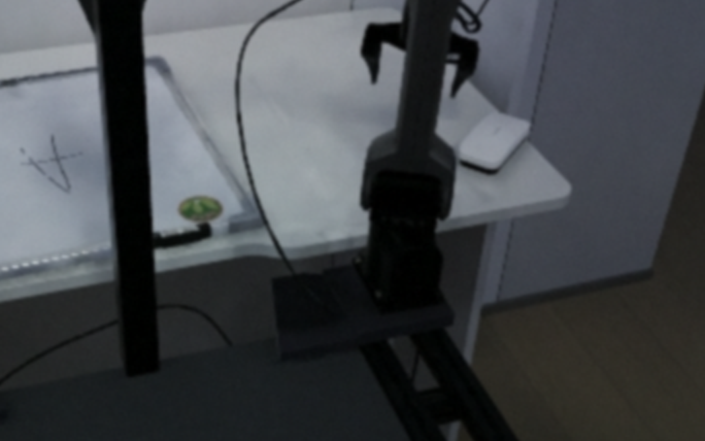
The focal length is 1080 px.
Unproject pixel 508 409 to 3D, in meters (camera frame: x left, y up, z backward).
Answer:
(-0.311, -0.378, -2.174)

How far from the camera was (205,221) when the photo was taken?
4.240 feet

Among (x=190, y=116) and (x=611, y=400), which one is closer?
(x=190, y=116)

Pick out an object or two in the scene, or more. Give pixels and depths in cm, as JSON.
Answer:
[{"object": "white eraser", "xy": [487, 145], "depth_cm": 145.1}]

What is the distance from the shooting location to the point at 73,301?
1957mm

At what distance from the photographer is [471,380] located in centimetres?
115.6

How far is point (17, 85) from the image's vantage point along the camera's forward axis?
5.012 feet

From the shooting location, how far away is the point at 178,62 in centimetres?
164.4

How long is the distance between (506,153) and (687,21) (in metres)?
0.885

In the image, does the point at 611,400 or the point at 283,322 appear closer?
the point at 283,322

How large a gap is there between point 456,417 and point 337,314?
174mm

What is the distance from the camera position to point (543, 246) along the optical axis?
7.750 ft

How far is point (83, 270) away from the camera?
1.223 meters

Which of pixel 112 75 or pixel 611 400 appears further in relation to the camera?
pixel 611 400

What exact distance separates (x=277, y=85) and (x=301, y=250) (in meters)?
0.395

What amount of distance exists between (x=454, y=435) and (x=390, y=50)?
73.9 centimetres

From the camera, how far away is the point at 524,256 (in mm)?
2358

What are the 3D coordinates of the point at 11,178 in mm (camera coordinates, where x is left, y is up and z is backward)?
(430, 53, -1338)
